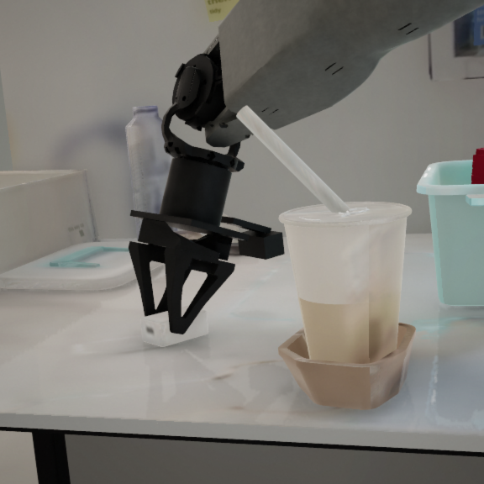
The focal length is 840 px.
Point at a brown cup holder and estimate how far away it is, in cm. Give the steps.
Position in the image: (354, 395)
Endpoints: (290, 371), (408, 365)
Size in the image = sqrt((408 - 290)^2 + (371 - 365)^2) = 118 px
Physical size: about 8.6 cm
Distance = focal length * physical size / size in the image = 840 * 8.6 / 118 = 61.2 cm
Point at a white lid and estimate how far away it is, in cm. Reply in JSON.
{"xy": [79, 272], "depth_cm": 103.8}
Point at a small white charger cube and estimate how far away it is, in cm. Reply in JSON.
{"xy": [155, 335], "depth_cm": 75.8}
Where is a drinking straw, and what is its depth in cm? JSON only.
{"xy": [284, 150], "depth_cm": 61.4}
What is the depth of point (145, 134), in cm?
123.6
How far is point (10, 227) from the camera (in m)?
1.134
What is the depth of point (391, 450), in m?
0.638
